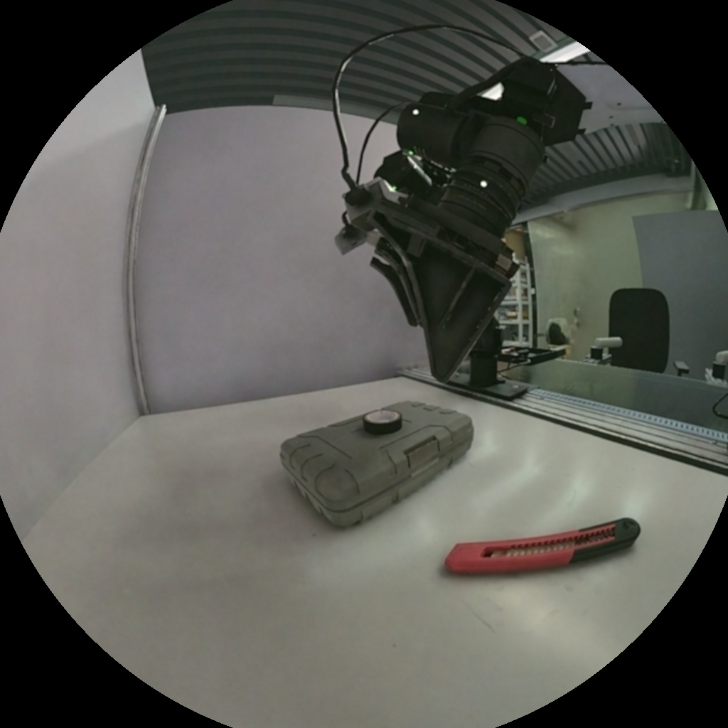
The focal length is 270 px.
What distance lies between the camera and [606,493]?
15.6 cm

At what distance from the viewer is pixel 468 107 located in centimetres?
13.5

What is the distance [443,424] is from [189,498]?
0.285 m

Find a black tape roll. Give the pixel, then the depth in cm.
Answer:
[374, 424], 25.8 cm

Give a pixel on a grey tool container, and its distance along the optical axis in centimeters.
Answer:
(355, 478), 19.0 centimeters

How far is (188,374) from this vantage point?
0.570 m

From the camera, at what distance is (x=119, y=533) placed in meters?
0.136

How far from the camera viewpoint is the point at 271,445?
35.3cm

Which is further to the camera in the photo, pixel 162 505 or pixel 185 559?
pixel 162 505

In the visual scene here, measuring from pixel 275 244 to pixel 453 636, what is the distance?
0.764m

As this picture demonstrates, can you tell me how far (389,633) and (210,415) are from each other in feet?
1.711

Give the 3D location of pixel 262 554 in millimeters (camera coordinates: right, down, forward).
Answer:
(-77, 144, 155)

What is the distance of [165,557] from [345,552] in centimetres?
14.9

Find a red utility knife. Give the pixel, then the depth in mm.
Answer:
(504, 561), 120 mm

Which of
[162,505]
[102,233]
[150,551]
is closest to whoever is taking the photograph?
[150,551]

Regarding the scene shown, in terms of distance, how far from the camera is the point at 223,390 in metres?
0.611

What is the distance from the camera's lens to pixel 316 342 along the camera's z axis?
0.698 m

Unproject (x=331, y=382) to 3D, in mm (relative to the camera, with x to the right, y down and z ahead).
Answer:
(-89, 50, 726)

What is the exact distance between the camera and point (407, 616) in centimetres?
10.3

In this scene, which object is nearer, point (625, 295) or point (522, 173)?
point (522, 173)
